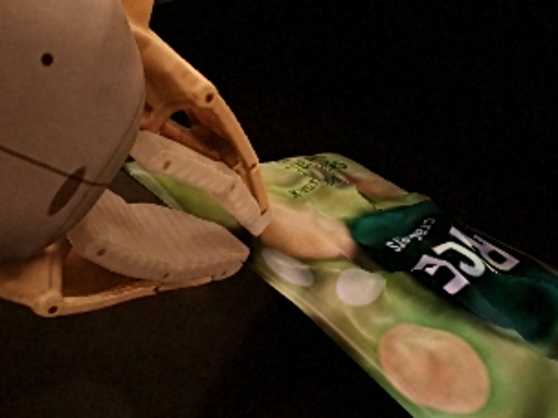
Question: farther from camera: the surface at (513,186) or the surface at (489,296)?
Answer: surface at (513,186)

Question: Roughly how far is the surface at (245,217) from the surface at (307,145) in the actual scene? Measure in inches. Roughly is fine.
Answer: 11

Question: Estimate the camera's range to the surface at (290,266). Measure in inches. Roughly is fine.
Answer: 10

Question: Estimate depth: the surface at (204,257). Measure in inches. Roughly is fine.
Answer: 10

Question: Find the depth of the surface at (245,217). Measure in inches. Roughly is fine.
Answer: 10

